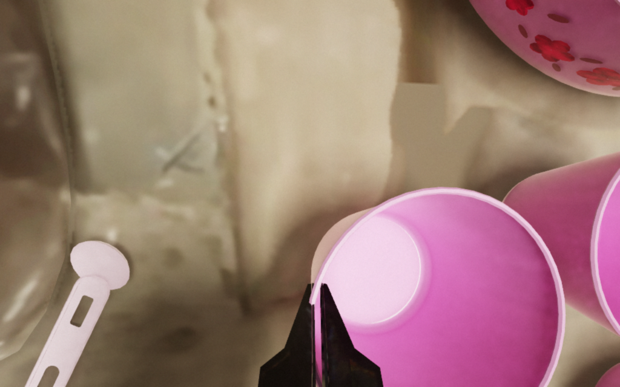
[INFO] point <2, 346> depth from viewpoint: 15 centimeters
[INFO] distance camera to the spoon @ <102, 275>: 17 centimeters
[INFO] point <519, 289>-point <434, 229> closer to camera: point <519, 289>
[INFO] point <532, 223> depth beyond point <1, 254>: 3 centimeters
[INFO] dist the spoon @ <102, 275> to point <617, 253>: 24 centimeters
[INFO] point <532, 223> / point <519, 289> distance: 4 centimeters
